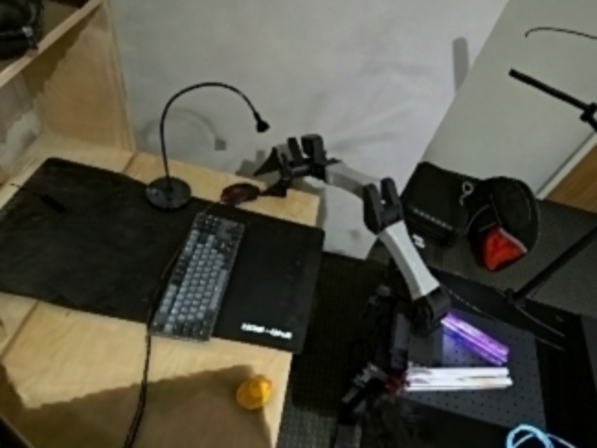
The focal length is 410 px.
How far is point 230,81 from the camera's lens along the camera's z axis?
1.472 meters

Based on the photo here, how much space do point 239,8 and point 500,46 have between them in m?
1.516

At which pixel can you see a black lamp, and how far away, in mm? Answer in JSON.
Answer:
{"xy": [158, 191], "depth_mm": 1230}

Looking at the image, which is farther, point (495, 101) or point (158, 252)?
point (495, 101)

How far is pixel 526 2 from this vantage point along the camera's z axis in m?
1.843

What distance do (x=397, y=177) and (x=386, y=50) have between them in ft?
1.839

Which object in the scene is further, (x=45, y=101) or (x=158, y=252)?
(x=45, y=101)

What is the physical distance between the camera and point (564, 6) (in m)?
1.812

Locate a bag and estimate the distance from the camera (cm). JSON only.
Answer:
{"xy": [500, 213], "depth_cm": 211.4}

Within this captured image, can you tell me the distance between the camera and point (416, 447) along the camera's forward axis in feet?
3.128

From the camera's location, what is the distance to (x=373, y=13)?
1188 millimetres

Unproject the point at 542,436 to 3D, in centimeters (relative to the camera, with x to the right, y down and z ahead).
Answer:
(65.8, 56.6, 99.1)

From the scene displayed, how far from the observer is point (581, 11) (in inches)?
71.33

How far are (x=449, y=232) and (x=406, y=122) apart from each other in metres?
0.968

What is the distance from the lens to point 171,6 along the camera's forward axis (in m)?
1.308

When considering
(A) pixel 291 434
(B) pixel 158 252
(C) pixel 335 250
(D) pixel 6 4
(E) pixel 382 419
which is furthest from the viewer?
(C) pixel 335 250

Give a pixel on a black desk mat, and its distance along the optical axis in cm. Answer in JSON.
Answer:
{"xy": [112, 248], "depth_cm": 112.2}

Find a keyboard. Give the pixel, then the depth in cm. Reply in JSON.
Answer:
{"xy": [193, 287], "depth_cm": 105.6}

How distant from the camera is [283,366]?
1003mm

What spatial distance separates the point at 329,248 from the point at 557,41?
1644mm

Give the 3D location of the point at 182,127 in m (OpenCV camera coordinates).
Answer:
(-0.425, -0.379, 1.678)
